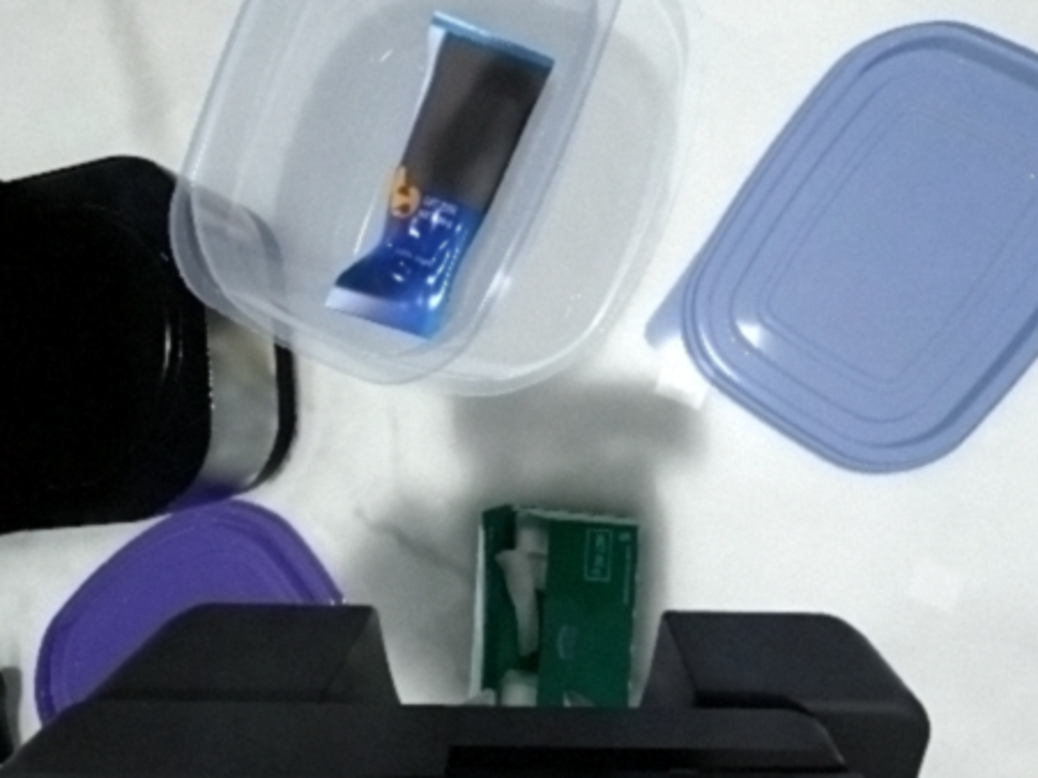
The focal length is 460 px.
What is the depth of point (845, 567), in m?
0.172
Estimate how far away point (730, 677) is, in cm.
3.9
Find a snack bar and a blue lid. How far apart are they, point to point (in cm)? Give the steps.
Snack bar: pixel (491, 81), depth ≈ 18.2 cm
Blue lid: pixel (965, 143), depth ≈ 16.8 cm
Gap across the image ≈ 17.8 cm
Depth gap = 18.2 - 16.8 = 1.4 cm
Total distance = √(gap across the image² + depth gap²) = √(17.8² + 1.4²) = 17.9 cm
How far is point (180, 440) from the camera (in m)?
0.170
